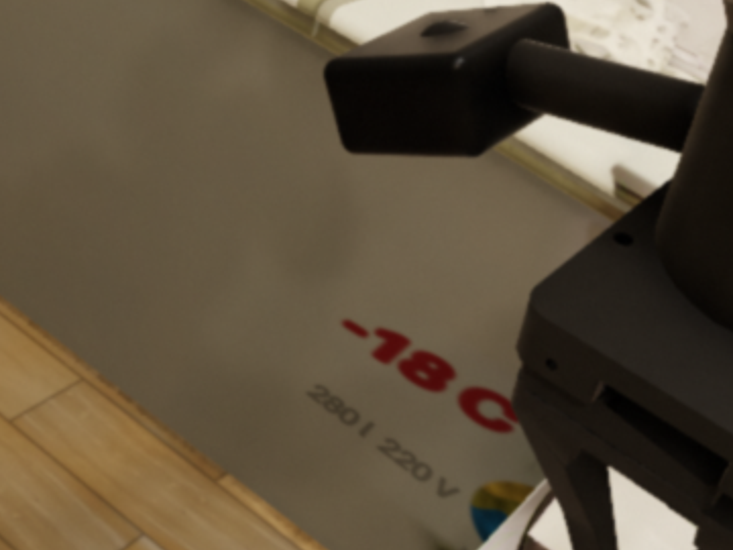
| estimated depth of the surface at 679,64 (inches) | 52.5 |
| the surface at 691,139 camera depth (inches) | 8.1 |
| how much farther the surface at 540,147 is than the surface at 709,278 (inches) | 37.5 |
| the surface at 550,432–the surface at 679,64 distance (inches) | 47.0 |
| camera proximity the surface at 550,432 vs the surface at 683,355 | surface at 683,355 |
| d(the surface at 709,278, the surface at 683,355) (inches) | 0.6 |
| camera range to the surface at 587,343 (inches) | 7.6 |
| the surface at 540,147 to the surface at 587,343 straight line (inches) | 38.5 |
